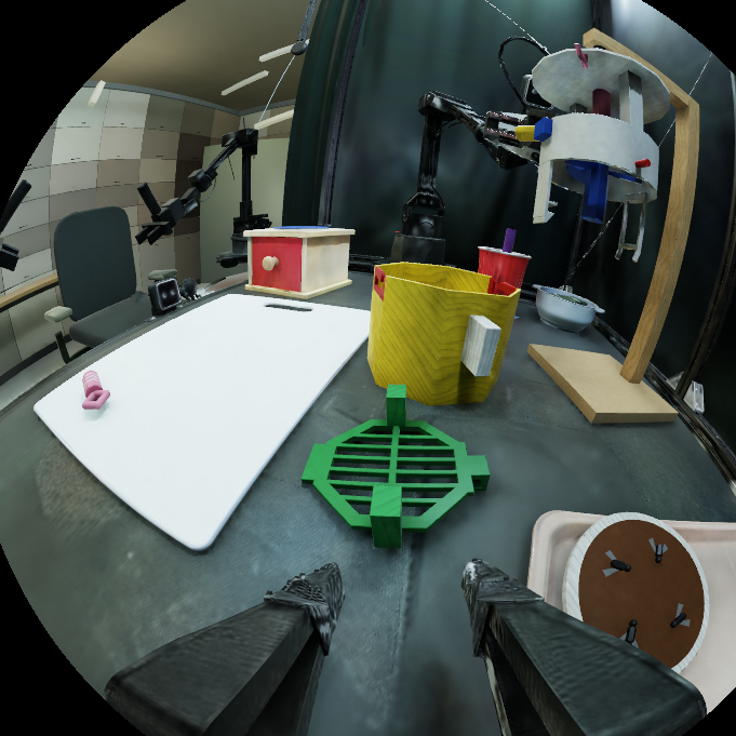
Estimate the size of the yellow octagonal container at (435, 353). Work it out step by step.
Actual span ≈ 12.0 cm
Edges: (369, 319), (505, 352)
Span in pixels = √((505 - 369)² + (352 - 319)²) = 140 px
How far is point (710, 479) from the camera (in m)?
0.180
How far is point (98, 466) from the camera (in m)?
0.113
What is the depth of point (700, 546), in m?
0.119
